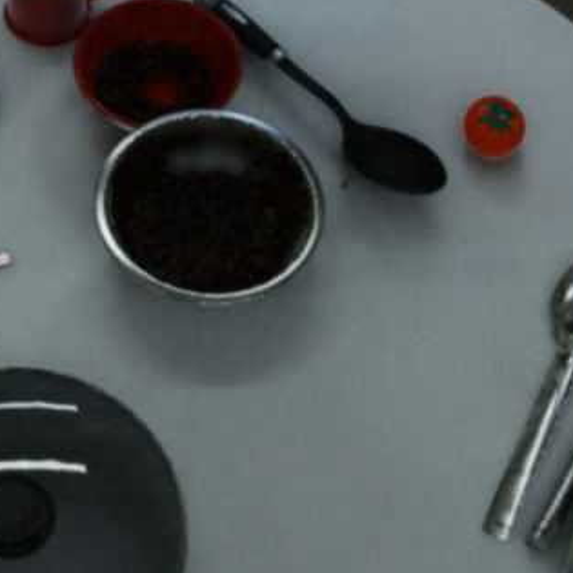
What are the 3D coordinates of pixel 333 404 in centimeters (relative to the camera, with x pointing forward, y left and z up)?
(110.5, -3.9, -9.9)

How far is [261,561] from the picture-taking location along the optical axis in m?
1.03

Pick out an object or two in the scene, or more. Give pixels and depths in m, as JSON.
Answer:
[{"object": "silver bowl", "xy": [208, 128], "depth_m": 1.147}, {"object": "cookware", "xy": [10, 550], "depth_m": 0.871}]

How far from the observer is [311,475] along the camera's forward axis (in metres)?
1.07

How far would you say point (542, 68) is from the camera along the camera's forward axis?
1.31 metres

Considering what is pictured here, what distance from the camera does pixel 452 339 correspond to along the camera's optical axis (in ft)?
3.77

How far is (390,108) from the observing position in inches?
49.66

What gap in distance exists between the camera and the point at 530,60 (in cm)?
131.0

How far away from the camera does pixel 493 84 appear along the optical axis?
129.0 centimetres

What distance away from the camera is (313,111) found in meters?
1.25
